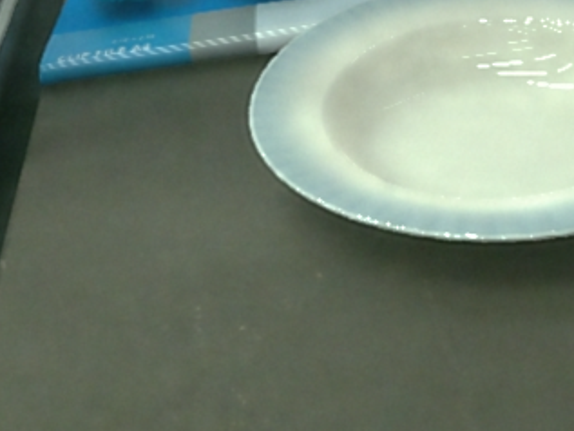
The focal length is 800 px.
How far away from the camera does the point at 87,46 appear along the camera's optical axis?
0.507 metres

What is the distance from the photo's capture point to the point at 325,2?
0.502 m

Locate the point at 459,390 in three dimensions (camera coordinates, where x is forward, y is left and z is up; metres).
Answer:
(0.277, -0.060, -0.061)

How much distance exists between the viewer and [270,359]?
0.303m

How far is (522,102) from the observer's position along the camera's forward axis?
1.292 feet

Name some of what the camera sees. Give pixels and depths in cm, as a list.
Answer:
- white plate [390, 143]: 38.3 cm

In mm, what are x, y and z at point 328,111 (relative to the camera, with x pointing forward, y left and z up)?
(372, -19, 48)

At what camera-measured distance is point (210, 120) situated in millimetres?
444

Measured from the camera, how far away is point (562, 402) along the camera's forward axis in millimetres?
266

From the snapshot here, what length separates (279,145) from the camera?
33.7cm

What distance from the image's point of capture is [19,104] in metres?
0.512
